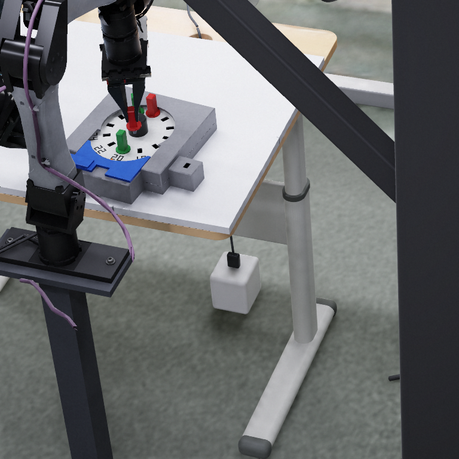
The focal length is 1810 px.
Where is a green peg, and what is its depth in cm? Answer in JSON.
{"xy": [126, 149], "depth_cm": 302.5}
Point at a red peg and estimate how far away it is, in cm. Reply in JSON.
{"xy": [131, 124], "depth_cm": 297.4}
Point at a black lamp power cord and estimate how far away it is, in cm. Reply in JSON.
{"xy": [235, 264], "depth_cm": 370.6}
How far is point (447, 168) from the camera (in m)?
1.57
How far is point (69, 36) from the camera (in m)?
3.37
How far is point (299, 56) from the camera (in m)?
1.61
